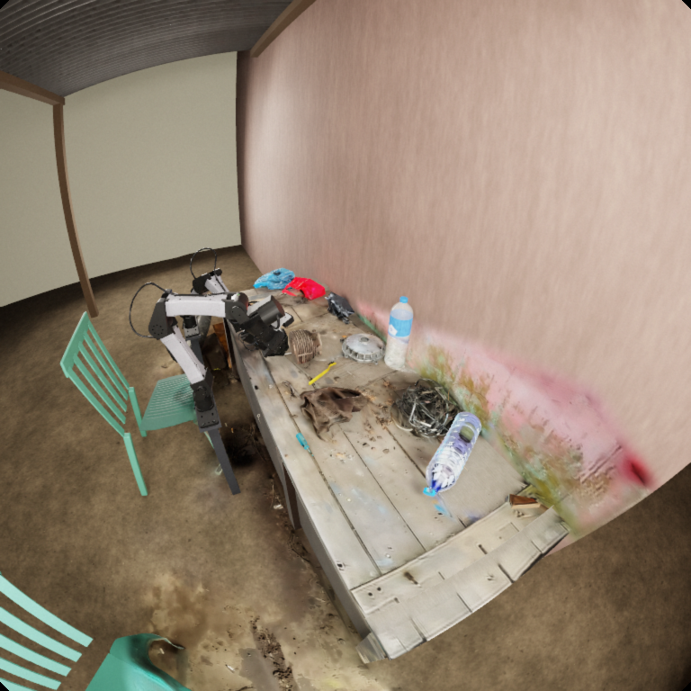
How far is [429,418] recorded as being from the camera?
1.10 meters

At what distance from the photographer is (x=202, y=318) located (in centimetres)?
208.6

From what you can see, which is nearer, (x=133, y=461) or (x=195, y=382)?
(x=195, y=382)

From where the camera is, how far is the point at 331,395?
3.868 feet

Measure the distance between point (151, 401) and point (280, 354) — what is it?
2.208 feet

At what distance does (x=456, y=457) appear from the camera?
890 mm

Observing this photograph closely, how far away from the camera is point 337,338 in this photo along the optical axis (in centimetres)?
152.8

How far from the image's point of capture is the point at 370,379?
4.250 ft

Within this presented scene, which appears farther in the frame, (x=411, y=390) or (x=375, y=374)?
(x=375, y=374)

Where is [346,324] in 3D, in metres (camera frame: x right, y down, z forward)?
(0.007, -0.104, 1.640)

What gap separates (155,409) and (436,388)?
121.1 cm

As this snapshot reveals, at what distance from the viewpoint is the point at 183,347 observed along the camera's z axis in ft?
3.12

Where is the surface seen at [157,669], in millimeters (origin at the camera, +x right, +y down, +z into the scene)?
(-519, 893, 490)

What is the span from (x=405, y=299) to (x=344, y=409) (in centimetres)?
46.0

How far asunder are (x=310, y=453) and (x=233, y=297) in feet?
1.71

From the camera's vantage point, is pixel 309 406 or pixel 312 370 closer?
pixel 309 406

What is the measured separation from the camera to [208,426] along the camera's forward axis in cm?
104.2
